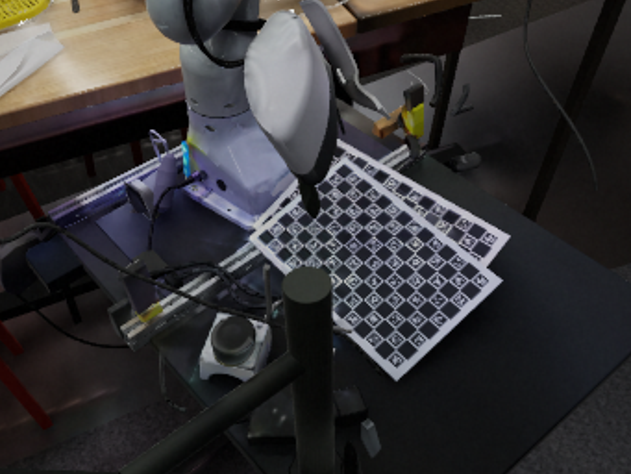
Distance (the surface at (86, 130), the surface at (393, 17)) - 0.60 m
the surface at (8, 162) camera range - 1.17 m
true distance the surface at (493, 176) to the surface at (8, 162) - 1.69 m
